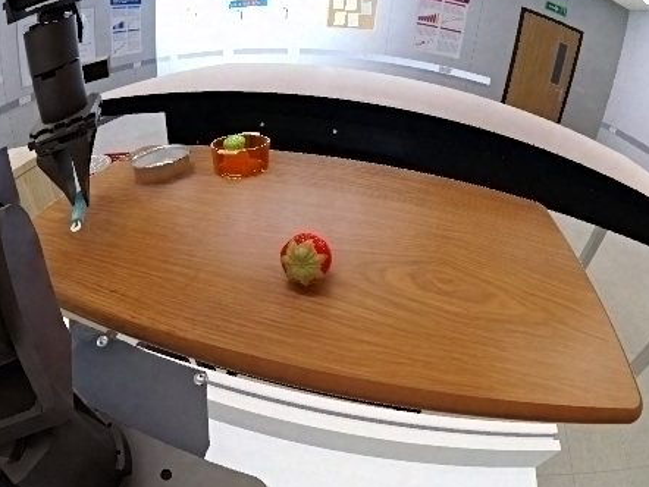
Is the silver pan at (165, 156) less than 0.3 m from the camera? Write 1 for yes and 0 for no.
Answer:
0
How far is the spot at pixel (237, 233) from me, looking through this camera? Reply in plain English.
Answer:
It's 0.32 m away.
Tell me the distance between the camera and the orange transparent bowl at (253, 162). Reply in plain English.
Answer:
Depth: 0.42 m.
